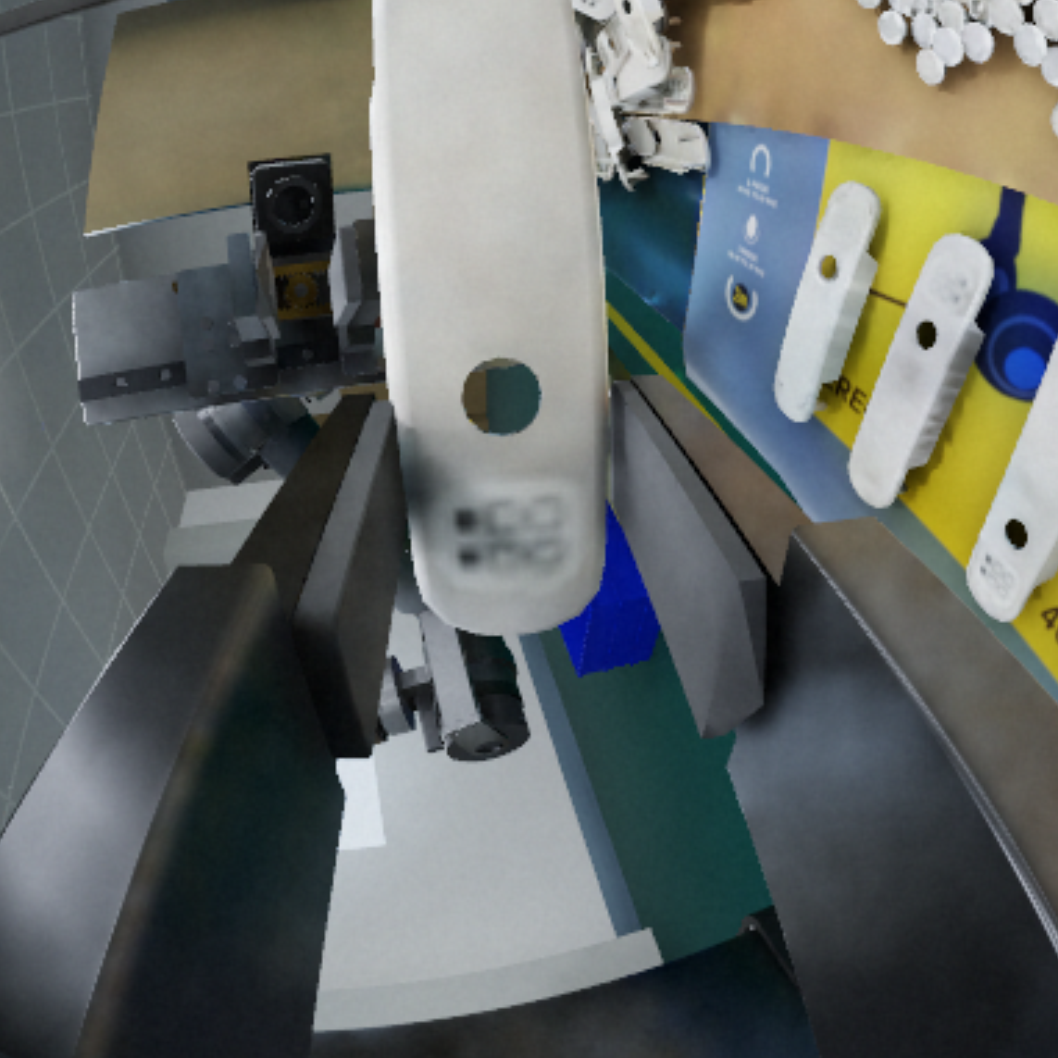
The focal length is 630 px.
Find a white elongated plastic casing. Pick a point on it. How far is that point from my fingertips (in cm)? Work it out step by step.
Where the fingertips would meet: at (507, 443), depth ≈ 7.9 cm
White elongated plastic casing: at (454, 159), depth ≈ 6.3 cm
Forward = object depth - fingertip depth = 6.3 - 7.9 = -1.6 cm
Right of the fingertips ≈ -0.6 cm
Down from the fingertips ≈ -3.1 cm
Straight-line distance = √(forward² + right² + down²) = √((-1.6)² + (-0.6)² + (-3.1)²) = 3.5 cm
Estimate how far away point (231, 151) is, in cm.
39.1
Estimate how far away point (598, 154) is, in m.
0.36
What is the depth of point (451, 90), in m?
0.06
